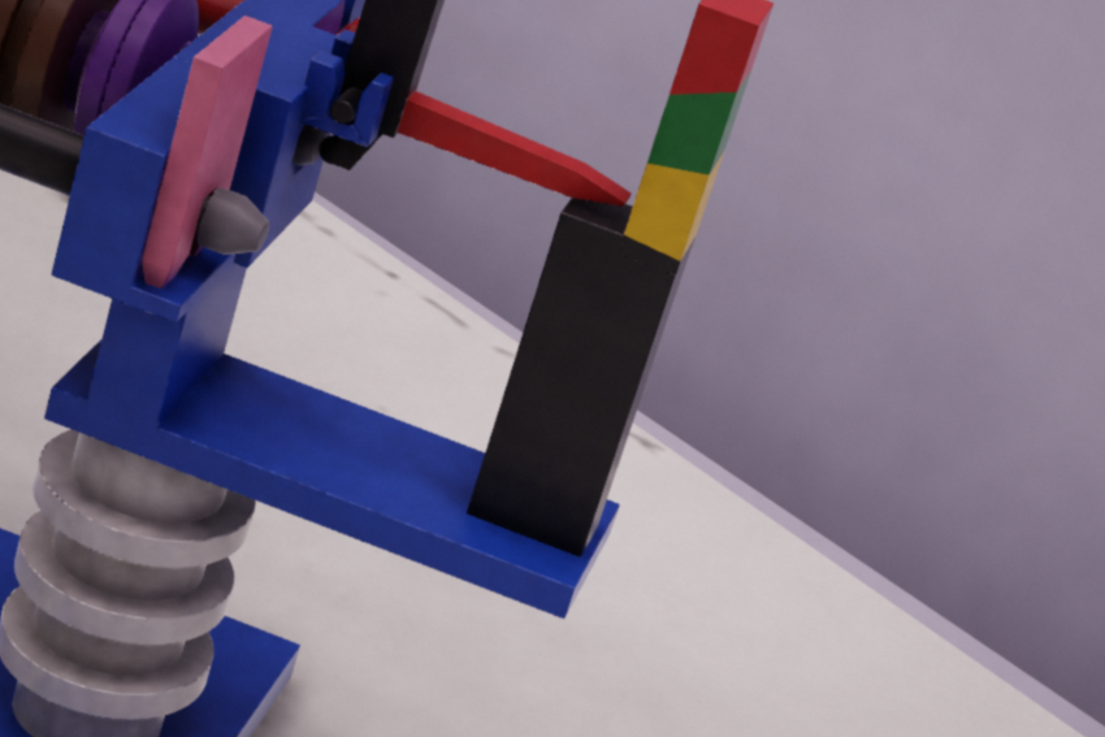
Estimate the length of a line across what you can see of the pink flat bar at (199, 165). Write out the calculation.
Actual span ≈ 5.0 cm
Endpoints: (170, 279), (238, 20)
Span in pixels = √((238 - 170)² + (279 - 20)²) = 268 px
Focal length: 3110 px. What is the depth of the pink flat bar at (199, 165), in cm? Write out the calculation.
Depth = focal length × actual span / span in pixels = 3110 × 5.0 / 268 = 58.0 cm
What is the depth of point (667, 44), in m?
0.996
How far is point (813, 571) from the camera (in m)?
0.889
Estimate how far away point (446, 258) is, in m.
1.073
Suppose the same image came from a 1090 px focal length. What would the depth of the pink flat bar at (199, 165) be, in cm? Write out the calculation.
Depth = focal length × actual span / span in pixels = 1090 × 5.0 / 268 = 20.3 cm
